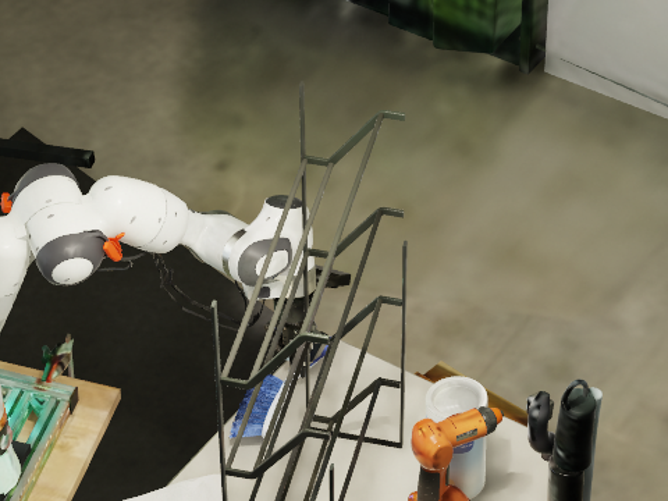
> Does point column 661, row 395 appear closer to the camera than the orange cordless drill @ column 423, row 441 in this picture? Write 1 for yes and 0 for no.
0
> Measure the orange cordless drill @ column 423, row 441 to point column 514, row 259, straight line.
Just about 6.5ft.
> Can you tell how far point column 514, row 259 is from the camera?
Looks like 19.9ft.
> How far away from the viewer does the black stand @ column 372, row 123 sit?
It's roughly 12.9ft from the lens.
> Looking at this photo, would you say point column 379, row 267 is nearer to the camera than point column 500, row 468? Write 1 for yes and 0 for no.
0
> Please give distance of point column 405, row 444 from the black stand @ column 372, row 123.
They're about 2.5ft apart.
